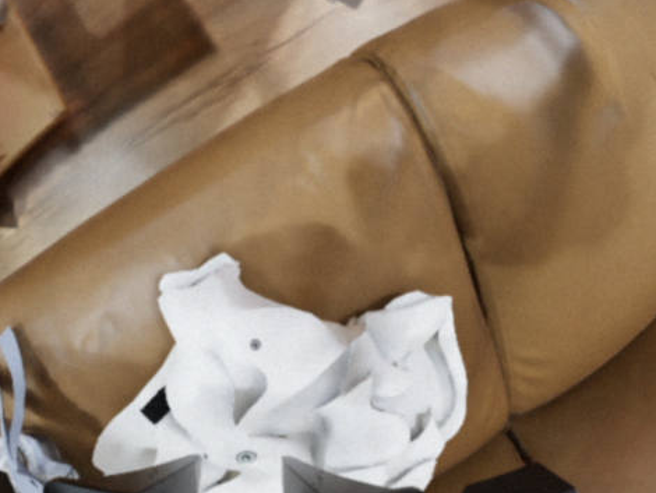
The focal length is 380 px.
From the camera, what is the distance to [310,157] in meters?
0.26

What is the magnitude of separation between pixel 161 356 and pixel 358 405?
0.17 metres

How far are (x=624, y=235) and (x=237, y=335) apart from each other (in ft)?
1.31

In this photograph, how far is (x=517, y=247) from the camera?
31.8 cm

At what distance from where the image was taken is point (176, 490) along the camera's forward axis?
0.353 ft

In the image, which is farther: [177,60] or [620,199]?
[177,60]

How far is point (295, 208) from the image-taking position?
0.883 ft

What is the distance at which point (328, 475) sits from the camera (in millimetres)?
115

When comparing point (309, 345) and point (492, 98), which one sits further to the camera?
point (492, 98)

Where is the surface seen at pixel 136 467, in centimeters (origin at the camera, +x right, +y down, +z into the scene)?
(-16.9, 22.0, 29.3)

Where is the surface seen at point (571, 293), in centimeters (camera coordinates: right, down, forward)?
(26.1, 5.7, 35.3)

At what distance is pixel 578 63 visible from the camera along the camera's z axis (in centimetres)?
24.7

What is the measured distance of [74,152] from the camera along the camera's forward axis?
24.27 inches

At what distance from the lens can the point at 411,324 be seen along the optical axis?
0.26 metres

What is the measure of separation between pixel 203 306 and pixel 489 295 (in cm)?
28.2

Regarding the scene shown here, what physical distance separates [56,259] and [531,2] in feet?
1.53

